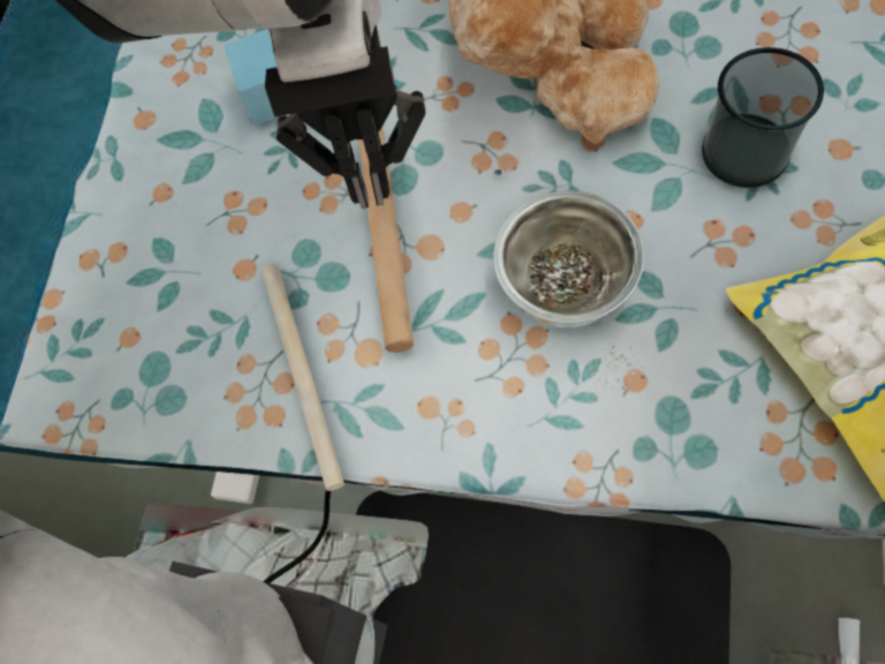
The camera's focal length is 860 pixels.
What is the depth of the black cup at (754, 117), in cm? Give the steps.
True span: about 13.0 cm
Edges: (720, 179), (791, 51)
Span in pixels = sqrt((791 - 720)^2 + (179 - 51)^2) = 146 px
Depth = focal length * true span / span in pixels = 860 * 13.0 / 146 = 76.6 cm
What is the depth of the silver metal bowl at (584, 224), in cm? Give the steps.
True span: about 13.4 cm
Edges: (518, 306), (618, 206)
Span in pixels = sqrt((618 - 518)^2 + (306 - 206)^2) = 141 px
Depth = focal length * true span / span in pixels = 860 * 13.4 / 141 = 81.7 cm
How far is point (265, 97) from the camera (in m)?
0.904
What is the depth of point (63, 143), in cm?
95.6
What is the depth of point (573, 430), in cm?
77.3
